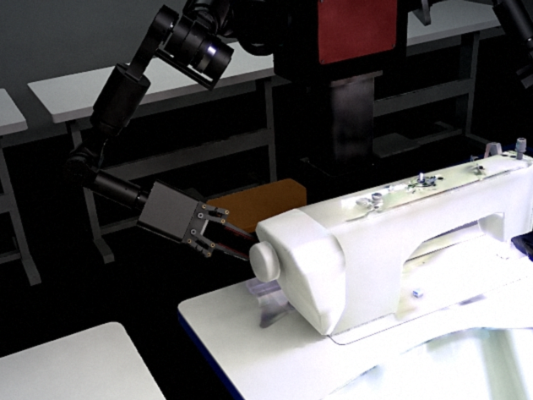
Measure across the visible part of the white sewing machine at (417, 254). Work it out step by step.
Physical span ≈ 27.7 cm
Endpoints: (393, 181), (436, 310)
Apparent span = sqrt((436 - 393)^2 + (310 - 181)^2) = 136 px
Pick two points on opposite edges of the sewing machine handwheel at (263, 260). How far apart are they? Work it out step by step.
Physical span ≈ 7.0 cm
Endpoints: (258, 243), (270, 280)
Apparent span = sqrt((270 - 258)^2 + (280 - 243)^2) = 39 px
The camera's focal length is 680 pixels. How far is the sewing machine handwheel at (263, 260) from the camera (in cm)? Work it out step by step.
Depth = focal length * physical span / apparent span = 680 * 7.0 / 39 = 122.1 cm
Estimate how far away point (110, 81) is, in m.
1.230
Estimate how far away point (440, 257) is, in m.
1.531
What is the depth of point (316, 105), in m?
1.872
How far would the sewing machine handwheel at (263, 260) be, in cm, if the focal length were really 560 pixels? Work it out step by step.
Depth = focal length * physical span / apparent span = 560 * 7.0 / 39 = 100.5 cm
